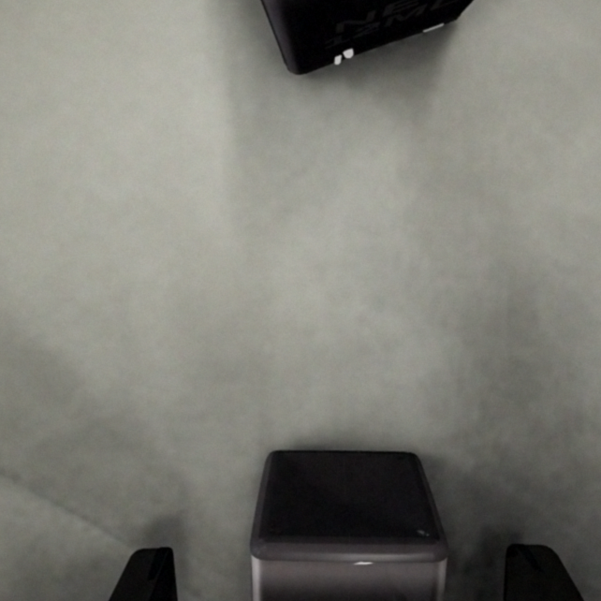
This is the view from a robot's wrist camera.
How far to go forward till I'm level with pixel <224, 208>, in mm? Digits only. 10
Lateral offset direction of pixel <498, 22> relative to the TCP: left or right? right
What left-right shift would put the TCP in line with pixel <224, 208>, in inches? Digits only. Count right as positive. -0.8
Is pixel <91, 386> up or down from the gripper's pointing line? up
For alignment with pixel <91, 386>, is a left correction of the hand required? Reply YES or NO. YES
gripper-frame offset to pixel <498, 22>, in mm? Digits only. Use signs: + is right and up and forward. (22, 91, 6)
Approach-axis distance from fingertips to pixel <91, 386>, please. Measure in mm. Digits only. 10
